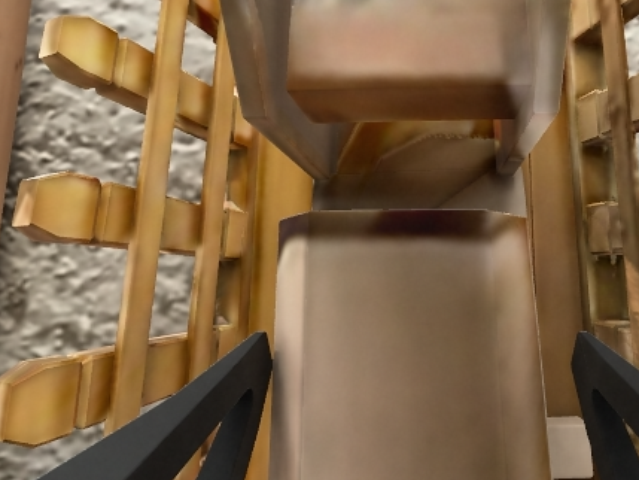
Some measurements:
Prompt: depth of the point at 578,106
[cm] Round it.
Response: 19

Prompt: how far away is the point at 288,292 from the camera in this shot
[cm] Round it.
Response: 13

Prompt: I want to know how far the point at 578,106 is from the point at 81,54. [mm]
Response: 220

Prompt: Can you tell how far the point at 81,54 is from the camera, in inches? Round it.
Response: 7

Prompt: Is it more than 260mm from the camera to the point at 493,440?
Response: No.

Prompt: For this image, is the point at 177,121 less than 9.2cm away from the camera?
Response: No.

